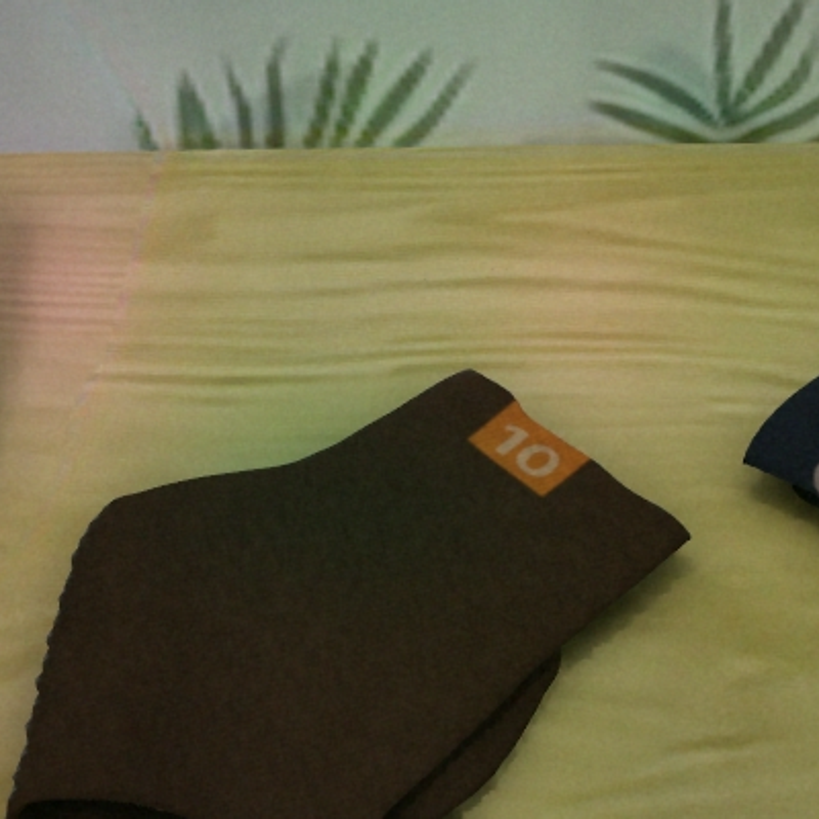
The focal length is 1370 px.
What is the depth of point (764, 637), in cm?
30.2
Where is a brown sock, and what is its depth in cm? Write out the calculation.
Pixel: (322, 586)
Endpoints: (20, 753), (671, 514)
Apparent size = √((671 − 20)² + (753 − 514)²) = 693 px
Physical size ≈ 15.2 cm
Distance = focal length × physical size / apparent size = 1370 × 15.2 / 693 = 30.0 cm
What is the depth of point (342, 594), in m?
0.298
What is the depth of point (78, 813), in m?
0.260
